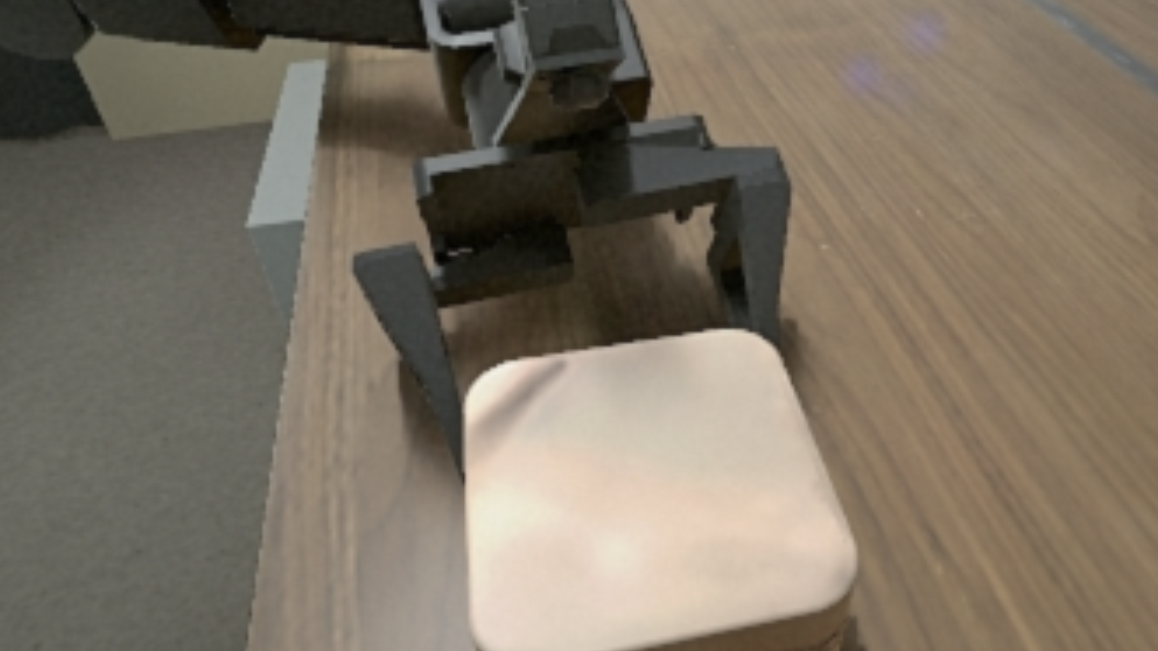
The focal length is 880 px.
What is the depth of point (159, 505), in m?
1.29
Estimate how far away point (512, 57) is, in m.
0.31
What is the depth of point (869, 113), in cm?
48.5
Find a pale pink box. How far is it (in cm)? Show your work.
Pixel: (624, 512)
Opposite edges: (465, 572), (839, 501)
Size in the image = sqrt((839 - 465)^2 + (572 - 501)^2) = 381 px
Actual size: about 9.7 cm
Distance from the camera = focal length * actual size / size in the image = 880 * 9.7 / 381 = 22.4 cm
